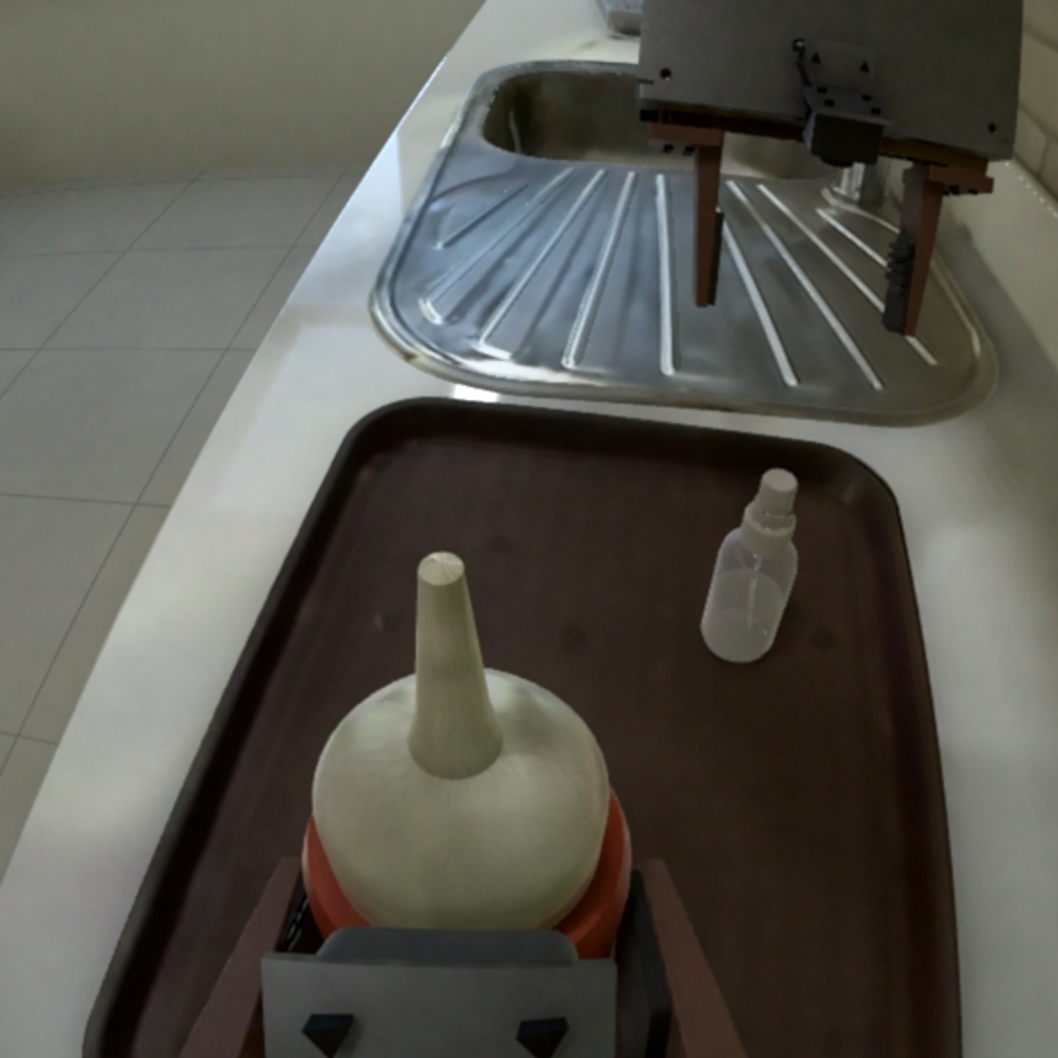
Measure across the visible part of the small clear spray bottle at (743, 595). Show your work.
Physical size ≈ 3.3 cm
Endpoints: (711, 587), (783, 607)
Size in pixels = √((783 − 711)² + (607 − 587)²) = 75 px
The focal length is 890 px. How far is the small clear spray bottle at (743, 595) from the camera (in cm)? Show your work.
Distance = focal length × physical size ÷ size in pixels = 890 × 3.3 ÷ 75 = 39.2 cm
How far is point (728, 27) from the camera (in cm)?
27.5
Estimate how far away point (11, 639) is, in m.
1.542
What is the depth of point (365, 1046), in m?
0.060
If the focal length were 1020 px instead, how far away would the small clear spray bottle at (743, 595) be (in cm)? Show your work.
Distance = focal length × physical size ÷ size in pixels = 1020 × 3.3 ÷ 75 = 44.9 cm
